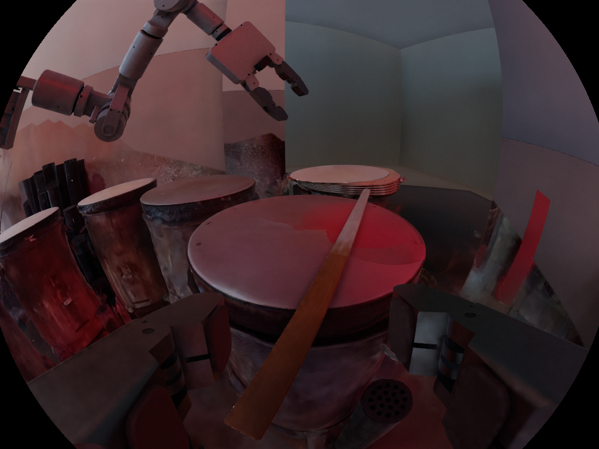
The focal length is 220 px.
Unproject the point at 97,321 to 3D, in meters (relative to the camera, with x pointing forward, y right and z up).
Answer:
(0.605, -0.904, -0.433)

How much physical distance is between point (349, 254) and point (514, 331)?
23.6cm

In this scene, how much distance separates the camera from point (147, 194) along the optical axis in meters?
0.569

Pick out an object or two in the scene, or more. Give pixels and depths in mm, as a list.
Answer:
- briquette column [357, 441]: 329 mm
- pale round disc [322, 175]: 770 mm
- red tapered cylinder [72, 309]: 478 mm
- dark perforated cylinder [383, 397]: 296 mm
- long wooden stick [274, 380]: 115 mm

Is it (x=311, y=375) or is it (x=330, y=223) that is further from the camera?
(x=330, y=223)

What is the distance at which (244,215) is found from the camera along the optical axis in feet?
1.346

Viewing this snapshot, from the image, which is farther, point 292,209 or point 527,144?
point 527,144

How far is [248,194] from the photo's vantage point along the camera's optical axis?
604mm

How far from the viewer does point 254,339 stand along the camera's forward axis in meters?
0.220

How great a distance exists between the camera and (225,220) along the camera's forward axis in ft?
1.269

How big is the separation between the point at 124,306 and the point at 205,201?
74.8 centimetres

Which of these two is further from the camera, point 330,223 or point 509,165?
point 509,165

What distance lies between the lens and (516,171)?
74.0cm

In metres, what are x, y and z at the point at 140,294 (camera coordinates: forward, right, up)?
(0.721, -0.678, -0.297)

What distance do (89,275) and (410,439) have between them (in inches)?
66.62

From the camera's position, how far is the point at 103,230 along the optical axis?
586 millimetres

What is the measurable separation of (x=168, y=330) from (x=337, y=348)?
194mm

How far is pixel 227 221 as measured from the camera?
381 millimetres
